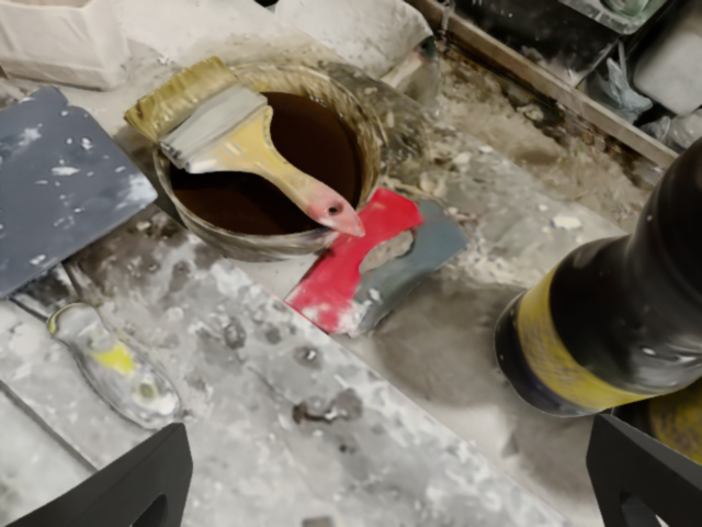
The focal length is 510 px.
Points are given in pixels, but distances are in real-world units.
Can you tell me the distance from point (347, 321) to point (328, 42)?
0.54 metres

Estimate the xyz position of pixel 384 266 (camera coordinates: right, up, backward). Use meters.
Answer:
(0.028, -0.002, -0.426)

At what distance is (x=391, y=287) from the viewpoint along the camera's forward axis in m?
0.42

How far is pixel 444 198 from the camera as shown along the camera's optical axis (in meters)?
0.47

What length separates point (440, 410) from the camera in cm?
38.6

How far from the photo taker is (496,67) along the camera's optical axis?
4.867 feet

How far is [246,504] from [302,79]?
347 millimetres

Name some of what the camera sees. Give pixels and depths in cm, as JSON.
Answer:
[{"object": "yellow handled paintbrush", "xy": [196, 142], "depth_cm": 39.0}, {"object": "scraper", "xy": [61, 314], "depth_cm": 35.0}]

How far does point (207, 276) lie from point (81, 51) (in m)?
0.23

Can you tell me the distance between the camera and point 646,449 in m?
0.09

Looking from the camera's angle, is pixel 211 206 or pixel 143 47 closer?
pixel 211 206

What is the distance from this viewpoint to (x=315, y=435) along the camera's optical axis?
34.5 cm

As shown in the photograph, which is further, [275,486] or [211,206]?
[211,206]

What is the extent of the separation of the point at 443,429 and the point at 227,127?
0.895 ft

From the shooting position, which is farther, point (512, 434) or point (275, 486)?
point (512, 434)

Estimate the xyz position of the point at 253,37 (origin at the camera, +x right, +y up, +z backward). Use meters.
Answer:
(-0.100, 0.233, -0.532)

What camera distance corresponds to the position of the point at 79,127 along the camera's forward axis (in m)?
0.40

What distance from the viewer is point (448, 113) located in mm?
1478
